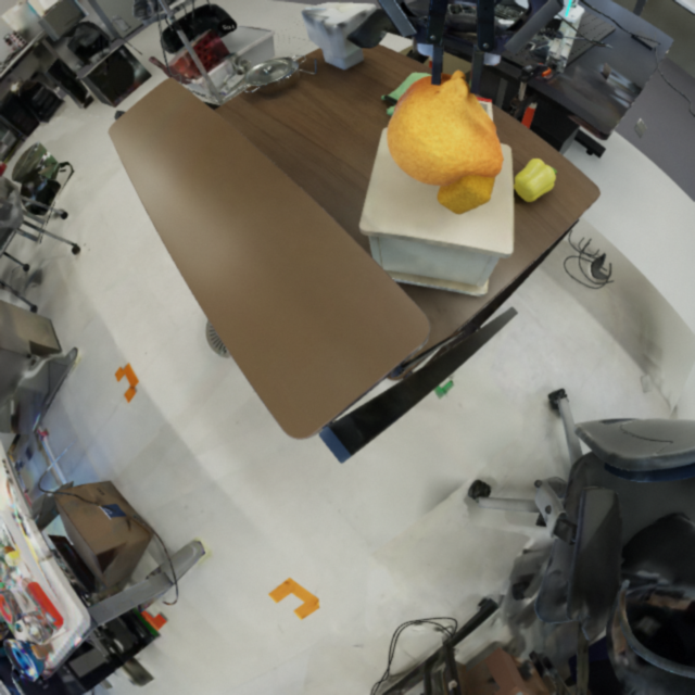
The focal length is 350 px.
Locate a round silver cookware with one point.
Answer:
[258, 75]

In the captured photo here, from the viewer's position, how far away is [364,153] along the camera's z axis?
0.468 m

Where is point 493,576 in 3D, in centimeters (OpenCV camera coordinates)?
(48.1, 75.3, 90.0)

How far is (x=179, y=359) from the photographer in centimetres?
122.5

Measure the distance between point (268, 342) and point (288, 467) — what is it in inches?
35.23

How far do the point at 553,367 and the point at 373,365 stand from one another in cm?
100.6

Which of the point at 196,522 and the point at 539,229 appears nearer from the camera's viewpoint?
the point at 539,229

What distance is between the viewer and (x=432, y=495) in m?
0.997

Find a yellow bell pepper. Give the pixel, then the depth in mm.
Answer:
(541, 180), 377 mm

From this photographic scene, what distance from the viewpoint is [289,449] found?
109.4cm

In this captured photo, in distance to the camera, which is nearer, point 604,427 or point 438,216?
point 438,216

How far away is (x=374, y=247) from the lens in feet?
1.175

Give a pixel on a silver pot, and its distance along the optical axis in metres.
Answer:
(289, 79), 0.513 metres

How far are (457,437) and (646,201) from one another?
4.645 feet

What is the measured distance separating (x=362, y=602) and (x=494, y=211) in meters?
1.180

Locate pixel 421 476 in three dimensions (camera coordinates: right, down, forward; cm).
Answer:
(23.2, 40.1, 101.6)

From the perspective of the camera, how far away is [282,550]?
1020mm

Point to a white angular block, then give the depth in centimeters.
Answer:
(339, 49), 44.2 centimeters

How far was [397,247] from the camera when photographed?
348 mm

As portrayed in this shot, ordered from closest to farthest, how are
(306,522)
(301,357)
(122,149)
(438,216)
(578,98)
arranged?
(301,357)
(438,216)
(122,149)
(578,98)
(306,522)

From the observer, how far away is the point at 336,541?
1005mm
